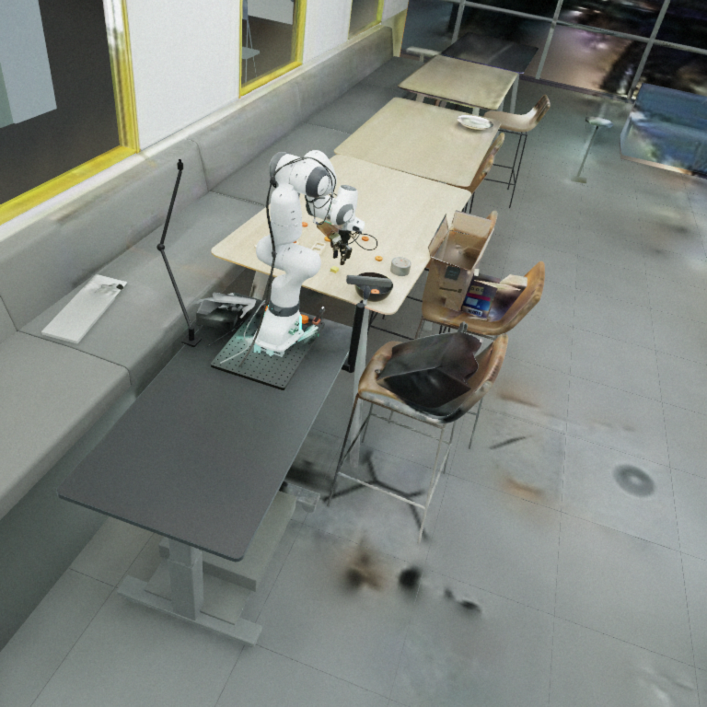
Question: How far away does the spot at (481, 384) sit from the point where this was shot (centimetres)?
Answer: The camera is 235 cm from the spot at (481, 384).

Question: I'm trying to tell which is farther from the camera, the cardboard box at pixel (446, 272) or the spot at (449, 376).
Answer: The cardboard box at pixel (446, 272) is deeper.

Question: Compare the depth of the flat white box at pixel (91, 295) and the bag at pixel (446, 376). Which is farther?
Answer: My answer is the flat white box.

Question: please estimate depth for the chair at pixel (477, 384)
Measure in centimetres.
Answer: Maybe 246 cm.

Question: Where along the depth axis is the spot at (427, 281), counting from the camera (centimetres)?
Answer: Somewhere near 308 cm.

